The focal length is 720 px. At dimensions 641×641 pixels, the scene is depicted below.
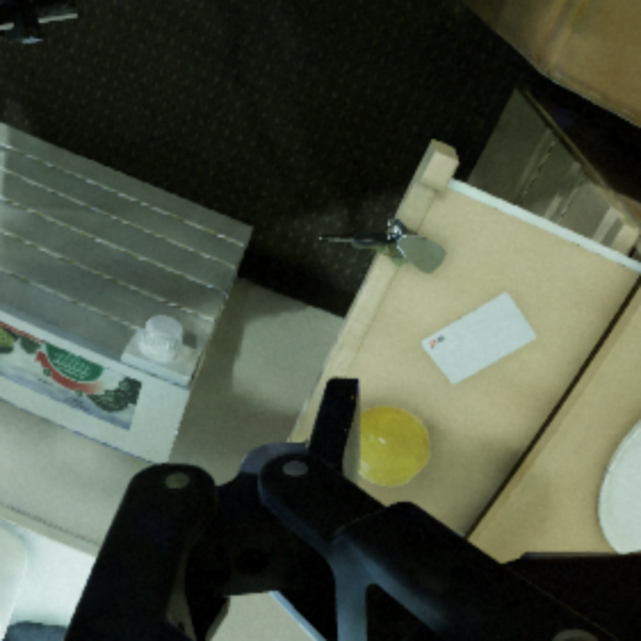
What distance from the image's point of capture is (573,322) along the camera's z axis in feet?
1.925

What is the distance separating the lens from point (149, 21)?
44.78 inches

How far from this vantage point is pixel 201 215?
1.095m

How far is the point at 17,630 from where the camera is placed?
0.730 meters

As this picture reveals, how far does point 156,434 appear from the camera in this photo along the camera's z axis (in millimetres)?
796

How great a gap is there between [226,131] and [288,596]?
1180 mm

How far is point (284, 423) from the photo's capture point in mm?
975

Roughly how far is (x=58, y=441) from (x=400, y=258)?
1.545 ft

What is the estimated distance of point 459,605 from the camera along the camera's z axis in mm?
78

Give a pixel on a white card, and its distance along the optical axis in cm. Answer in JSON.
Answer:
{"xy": [468, 341], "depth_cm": 60.0}

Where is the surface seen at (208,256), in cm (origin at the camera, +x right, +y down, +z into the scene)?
(-15.9, -8.8, 100.8)

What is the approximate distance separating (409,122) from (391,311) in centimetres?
69.0

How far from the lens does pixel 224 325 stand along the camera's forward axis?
3.645 ft

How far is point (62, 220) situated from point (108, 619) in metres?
0.920

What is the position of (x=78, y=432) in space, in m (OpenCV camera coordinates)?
(-0.284, 0.133, 0.808)
